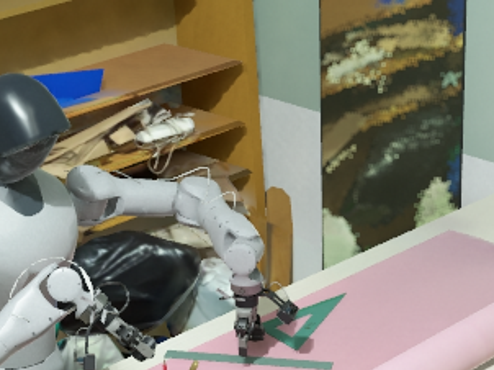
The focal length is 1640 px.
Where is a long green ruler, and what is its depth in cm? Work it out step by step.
Pixel: (226, 356)
Opposite edges: (165, 353), (331, 366)
Size in pixels = sqrt((331 - 165)^2 + (366 - 353)^2) = 167 px
True size ≈ 41.5 cm
Depth = focal length * true size / size in pixels = 1640 * 41.5 / 167 = 407.5 cm
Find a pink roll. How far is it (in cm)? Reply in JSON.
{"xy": [404, 297], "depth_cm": 433.5}
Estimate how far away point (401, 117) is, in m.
5.254
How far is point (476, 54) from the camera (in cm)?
497.2
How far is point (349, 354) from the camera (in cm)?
404.1
